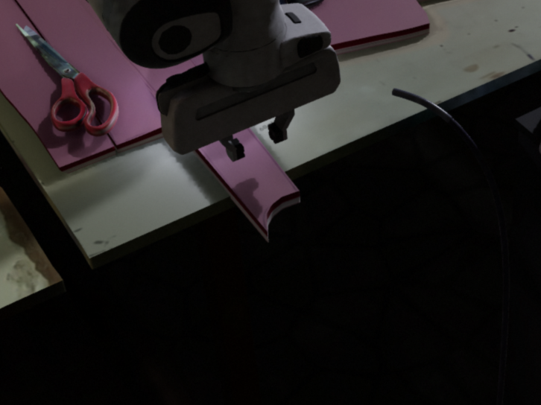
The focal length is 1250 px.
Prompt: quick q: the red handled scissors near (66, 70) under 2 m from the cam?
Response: Yes.

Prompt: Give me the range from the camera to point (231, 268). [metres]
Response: 1.8 m.

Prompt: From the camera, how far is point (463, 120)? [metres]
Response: 2.8 m.

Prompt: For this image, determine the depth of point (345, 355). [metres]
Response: 2.4 m.

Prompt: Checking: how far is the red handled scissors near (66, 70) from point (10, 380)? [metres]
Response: 1.0 m.

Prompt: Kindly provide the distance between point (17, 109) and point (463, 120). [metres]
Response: 1.5 m.

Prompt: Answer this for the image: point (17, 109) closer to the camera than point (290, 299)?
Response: Yes.

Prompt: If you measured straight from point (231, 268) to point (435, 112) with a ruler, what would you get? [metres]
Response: 0.6 m.

